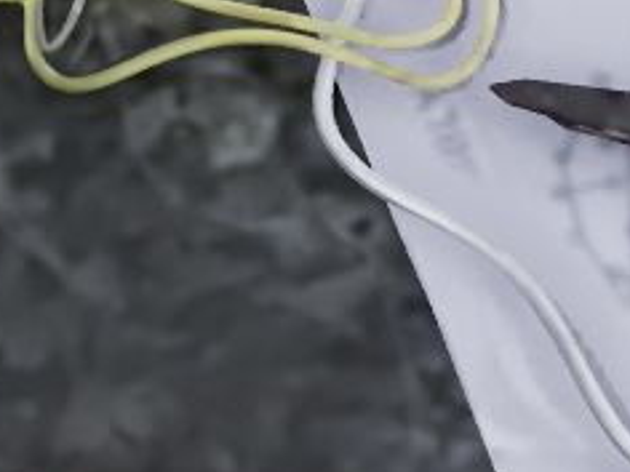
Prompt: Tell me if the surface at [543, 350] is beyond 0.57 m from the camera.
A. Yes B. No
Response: A. Yes

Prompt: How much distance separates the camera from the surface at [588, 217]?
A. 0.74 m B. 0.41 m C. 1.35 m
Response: C. 1.35 m

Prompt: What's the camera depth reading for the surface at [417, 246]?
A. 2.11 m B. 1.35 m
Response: B. 1.35 m

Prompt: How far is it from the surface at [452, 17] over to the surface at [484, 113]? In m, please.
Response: 0.02 m

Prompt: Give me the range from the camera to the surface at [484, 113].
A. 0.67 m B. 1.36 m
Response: B. 1.36 m

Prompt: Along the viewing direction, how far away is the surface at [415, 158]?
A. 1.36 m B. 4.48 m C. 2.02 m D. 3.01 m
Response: A. 1.36 m

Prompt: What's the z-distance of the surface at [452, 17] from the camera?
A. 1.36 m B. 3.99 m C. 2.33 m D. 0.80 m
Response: A. 1.36 m

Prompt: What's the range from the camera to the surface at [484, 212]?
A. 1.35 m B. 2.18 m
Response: A. 1.35 m

